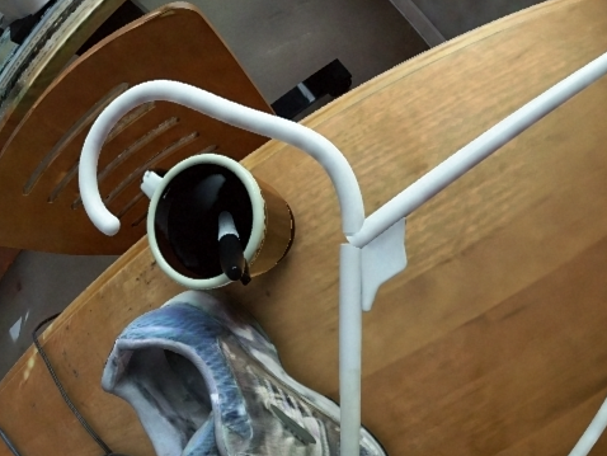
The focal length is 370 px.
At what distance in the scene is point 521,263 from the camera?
22.8cm

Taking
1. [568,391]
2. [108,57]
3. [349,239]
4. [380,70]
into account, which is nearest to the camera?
[349,239]

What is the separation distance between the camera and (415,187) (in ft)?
0.352

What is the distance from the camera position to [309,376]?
262 millimetres

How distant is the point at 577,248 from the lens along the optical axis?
0.217 m

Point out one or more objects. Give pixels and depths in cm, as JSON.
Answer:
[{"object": "white clothes hanger", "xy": [376, 254], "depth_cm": 11.0}]

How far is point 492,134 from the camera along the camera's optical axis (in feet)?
0.339

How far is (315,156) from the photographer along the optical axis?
111mm

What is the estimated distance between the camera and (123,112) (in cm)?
12.0

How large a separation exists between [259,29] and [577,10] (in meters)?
1.075

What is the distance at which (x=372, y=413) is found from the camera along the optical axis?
0.811 feet

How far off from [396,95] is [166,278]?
0.234 meters

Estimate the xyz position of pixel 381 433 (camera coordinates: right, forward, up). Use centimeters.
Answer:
(5.7, 24.4, -15.4)

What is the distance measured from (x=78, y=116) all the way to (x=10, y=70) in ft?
0.597

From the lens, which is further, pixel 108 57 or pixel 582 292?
pixel 108 57

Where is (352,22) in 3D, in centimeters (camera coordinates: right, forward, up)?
(13.3, 103.7, 64.9)

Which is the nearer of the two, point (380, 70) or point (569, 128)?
point (569, 128)

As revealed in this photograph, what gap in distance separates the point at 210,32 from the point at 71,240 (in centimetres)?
38.1
